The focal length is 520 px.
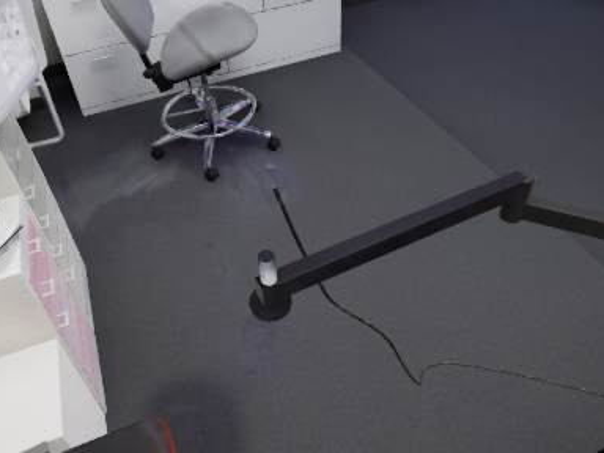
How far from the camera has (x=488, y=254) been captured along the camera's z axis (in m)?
2.043

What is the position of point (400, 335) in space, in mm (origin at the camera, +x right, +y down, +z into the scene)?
(332, 371, 1783)

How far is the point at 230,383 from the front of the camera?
1.669 meters

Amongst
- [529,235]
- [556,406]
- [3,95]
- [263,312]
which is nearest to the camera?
[263,312]

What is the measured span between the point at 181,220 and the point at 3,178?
953 mm

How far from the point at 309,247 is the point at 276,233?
16.3 centimetres

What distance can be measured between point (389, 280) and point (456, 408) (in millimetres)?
525

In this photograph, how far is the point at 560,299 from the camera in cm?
187.4

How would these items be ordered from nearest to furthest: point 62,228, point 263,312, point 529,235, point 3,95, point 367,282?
point 263,312 < point 3,95 < point 62,228 < point 367,282 < point 529,235

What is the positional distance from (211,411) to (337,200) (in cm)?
108.2

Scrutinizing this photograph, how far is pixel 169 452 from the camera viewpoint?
3.432 feet

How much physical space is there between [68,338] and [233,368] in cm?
54.5

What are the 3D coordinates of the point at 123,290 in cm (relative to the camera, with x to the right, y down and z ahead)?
(-69.3, 24.7, 197.0)

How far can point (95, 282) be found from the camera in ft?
6.575

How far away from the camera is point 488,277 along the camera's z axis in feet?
6.422

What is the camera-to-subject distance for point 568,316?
182.0 cm

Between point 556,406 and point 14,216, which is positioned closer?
point 14,216

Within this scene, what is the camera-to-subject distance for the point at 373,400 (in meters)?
1.614

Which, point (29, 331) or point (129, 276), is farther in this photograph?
point (129, 276)

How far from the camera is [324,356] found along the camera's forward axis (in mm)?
1732

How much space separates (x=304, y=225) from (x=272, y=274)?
1.709 metres

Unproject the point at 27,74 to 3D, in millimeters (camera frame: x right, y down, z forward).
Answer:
(-695, -384, 1271)

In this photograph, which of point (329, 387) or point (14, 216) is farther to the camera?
point (329, 387)
